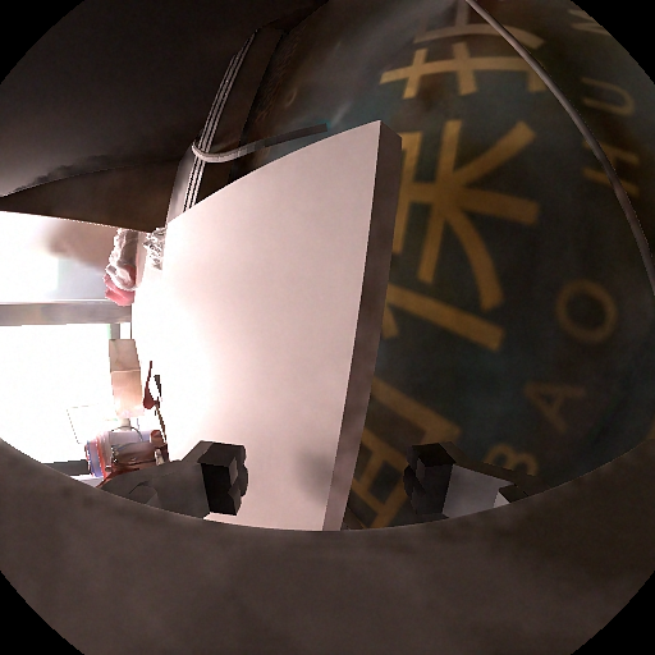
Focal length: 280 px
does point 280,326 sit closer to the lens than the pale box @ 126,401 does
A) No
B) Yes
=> B
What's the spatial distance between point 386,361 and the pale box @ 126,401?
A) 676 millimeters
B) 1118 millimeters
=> B
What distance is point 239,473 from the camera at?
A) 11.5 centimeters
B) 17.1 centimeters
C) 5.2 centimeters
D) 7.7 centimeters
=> D
